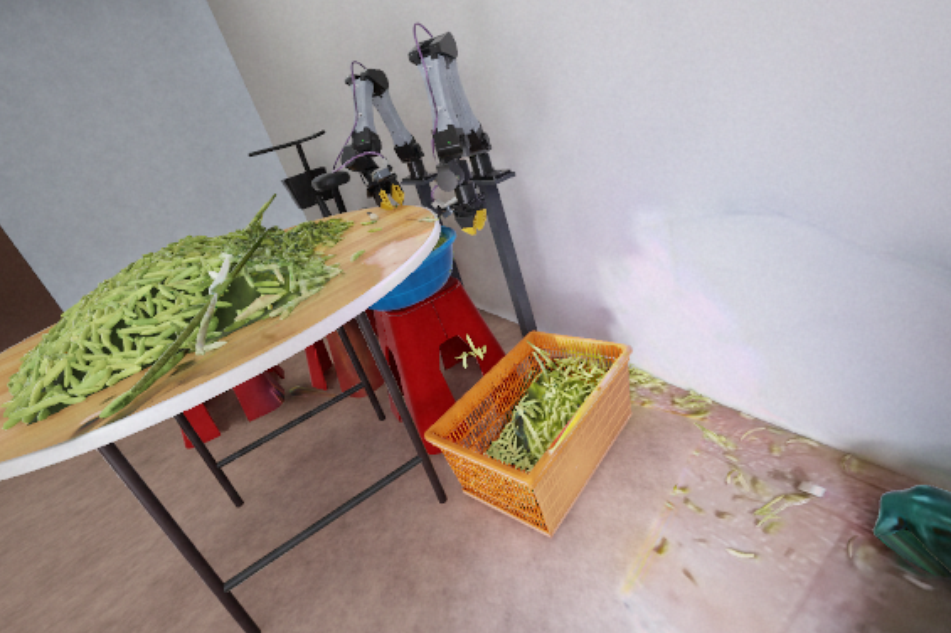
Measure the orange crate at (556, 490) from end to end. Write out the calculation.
True span ≈ 56.0 cm
Edge pixels: (478, 501), (583, 338)
Apparent span = sqrt((583 - 478)^2 + (501 - 338)^2) = 194 px
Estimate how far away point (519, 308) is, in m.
1.614
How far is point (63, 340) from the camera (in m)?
0.811
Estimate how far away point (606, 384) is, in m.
1.228
